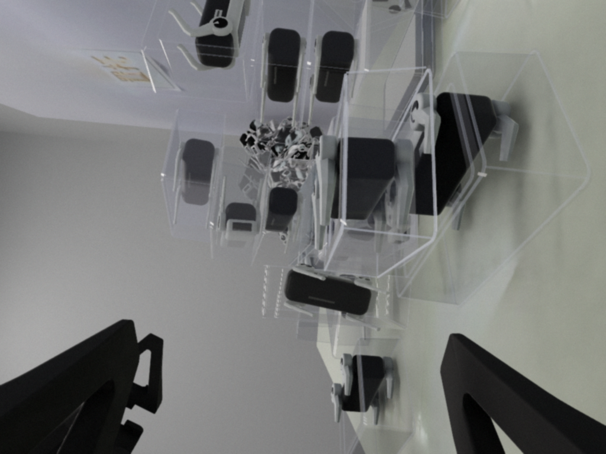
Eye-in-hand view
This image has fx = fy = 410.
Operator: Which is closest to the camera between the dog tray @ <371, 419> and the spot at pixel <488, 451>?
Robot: The closer one is the spot at pixel <488, 451>.
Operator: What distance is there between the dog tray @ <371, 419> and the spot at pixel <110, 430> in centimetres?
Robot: Somewhere around 36.3cm.
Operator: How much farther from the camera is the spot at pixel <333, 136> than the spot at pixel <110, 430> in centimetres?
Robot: About 17.0cm.
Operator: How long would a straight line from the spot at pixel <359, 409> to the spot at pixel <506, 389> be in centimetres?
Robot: I get 49.9cm.
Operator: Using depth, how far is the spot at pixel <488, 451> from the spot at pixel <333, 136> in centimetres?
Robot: Just about 20.6cm.
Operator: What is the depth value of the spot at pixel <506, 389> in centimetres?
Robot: I'd estimate 7.9cm.
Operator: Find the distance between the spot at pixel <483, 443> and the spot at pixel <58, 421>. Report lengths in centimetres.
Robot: They're about 8.9cm apart.
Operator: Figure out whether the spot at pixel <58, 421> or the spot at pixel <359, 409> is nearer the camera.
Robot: the spot at pixel <58, 421>
